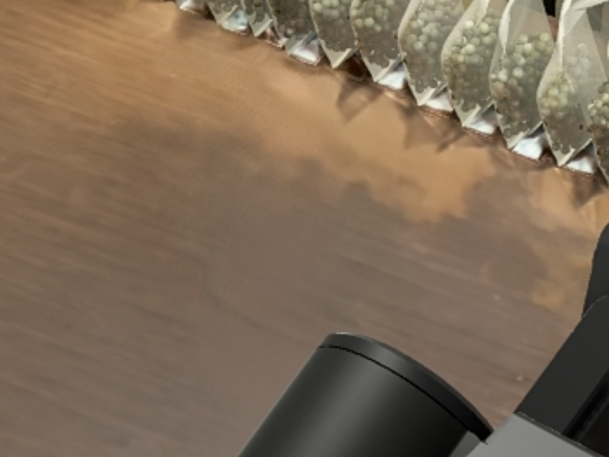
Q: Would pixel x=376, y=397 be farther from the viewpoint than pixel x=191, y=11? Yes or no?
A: no
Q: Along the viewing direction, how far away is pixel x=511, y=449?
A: 2.22 metres or so.
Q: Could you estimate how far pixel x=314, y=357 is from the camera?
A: The camera is 2.29 metres from pixel x=314, y=357.
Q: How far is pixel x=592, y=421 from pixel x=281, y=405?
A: The distance is about 0.36 metres.
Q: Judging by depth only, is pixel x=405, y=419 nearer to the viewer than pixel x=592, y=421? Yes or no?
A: yes
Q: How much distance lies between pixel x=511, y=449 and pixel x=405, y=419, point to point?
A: Best guess: 0.06 metres.
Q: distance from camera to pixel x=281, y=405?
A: That's 2.27 metres.
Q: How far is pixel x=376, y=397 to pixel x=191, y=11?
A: Just about 0.97 metres.
